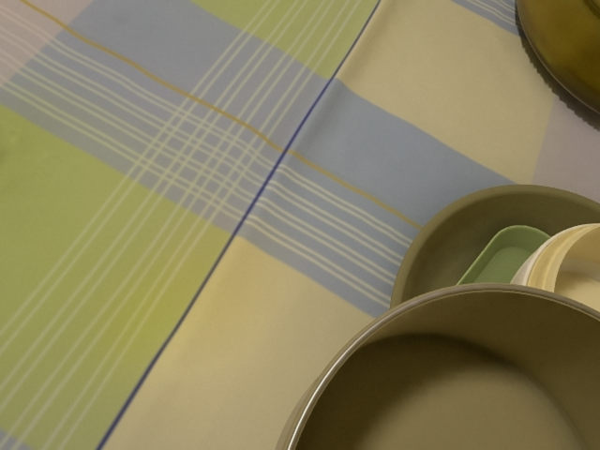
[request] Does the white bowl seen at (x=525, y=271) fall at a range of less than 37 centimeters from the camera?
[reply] Yes
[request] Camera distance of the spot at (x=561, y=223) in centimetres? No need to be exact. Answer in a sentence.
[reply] The spot at (x=561, y=223) has a depth from the camera of 31 centimeters.
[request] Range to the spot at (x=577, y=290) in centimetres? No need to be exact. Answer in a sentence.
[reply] The distance between the lens and the spot at (x=577, y=290) is 27 centimeters.
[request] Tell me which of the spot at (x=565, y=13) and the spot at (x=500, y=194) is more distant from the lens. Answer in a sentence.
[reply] Of the spot at (x=565, y=13) and the spot at (x=500, y=194), the one with the larger depth is the spot at (x=565, y=13).
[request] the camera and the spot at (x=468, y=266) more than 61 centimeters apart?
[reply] No
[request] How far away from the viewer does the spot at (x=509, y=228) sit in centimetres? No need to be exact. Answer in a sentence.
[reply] From where the picture was taken, the spot at (x=509, y=228) is about 30 centimeters away.
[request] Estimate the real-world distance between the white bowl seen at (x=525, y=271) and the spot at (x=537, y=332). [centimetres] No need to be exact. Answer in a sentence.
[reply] The 3D distance between the white bowl seen at (x=525, y=271) and the spot at (x=537, y=332) comes to 10 centimeters.
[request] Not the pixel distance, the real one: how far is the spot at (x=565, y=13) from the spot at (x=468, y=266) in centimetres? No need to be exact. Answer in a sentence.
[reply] The 3D distance between the spot at (x=565, y=13) and the spot at (x=468, y=266) comes to 20 centimeters.
